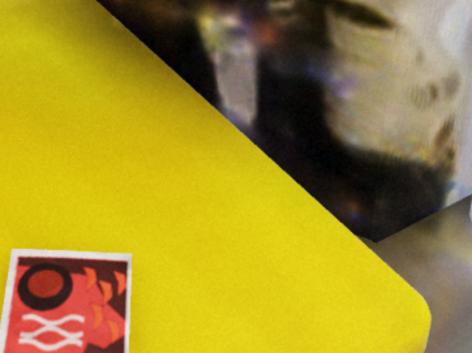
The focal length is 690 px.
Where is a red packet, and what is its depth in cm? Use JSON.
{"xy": [59, 331], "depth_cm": 25.1}
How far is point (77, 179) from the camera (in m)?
0.32
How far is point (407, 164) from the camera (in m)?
0.43
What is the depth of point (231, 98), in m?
0.44
